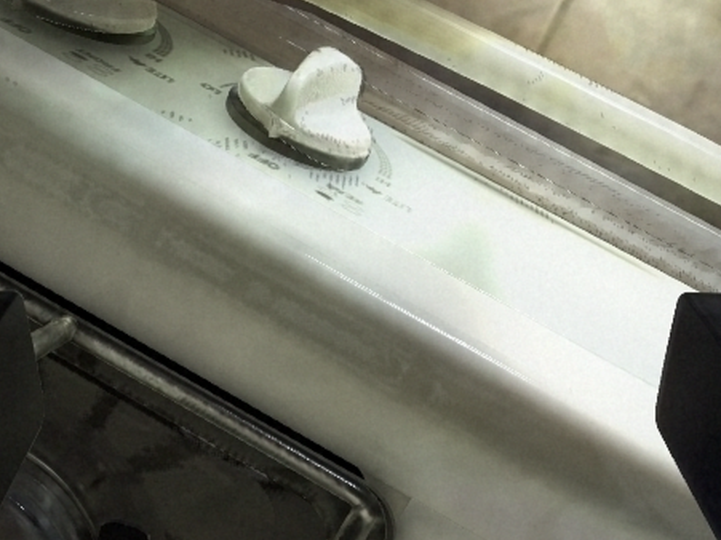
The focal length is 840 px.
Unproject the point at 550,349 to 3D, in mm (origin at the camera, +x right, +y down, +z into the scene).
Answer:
(51, 21, 229)

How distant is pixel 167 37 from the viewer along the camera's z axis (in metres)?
0.30

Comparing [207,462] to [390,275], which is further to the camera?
[207,462]

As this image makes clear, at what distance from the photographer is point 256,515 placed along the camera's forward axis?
10.47 inches

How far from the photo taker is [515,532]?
0.762 ft

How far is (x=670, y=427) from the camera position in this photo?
112 mm

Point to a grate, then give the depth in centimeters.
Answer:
(355, 532), 22.0 centimeters

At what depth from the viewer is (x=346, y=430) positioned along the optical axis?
23.4 centimetres

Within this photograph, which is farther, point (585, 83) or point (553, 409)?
point (585, 83)

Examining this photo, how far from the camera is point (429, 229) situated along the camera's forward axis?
0.26 meters

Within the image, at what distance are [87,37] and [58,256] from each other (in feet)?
0.26

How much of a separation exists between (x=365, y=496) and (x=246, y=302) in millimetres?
62

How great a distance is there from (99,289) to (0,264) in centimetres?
5.2

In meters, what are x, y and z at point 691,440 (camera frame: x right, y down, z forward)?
(0.041, 0.021, 0.105)

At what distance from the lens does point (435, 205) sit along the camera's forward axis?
0.28 m

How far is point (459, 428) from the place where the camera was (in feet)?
0.74

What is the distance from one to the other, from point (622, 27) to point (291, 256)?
94.5 centimetres

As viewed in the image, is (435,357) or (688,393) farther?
(435,357)
